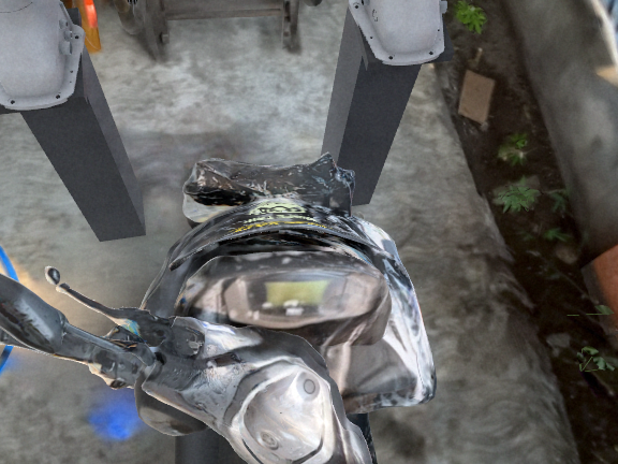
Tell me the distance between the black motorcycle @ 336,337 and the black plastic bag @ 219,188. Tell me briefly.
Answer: About 29.6 cm.
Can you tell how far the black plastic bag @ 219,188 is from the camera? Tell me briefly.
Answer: About 103.8 cm.
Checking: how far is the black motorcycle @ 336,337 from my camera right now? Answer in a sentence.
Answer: I'd estimate 95.5 cm.
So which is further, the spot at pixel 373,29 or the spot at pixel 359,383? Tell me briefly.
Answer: The spot at pixel 373,29, by depth.
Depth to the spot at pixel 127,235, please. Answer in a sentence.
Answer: It's about 198.9 cm away.
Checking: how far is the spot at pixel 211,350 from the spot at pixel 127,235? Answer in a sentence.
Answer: It's about 124.0 cm.
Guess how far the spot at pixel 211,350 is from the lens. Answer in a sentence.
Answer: I'd estimate 83.3 cm.
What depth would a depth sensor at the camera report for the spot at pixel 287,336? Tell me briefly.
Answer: Roughly 93.7 cm from the viewpoint.
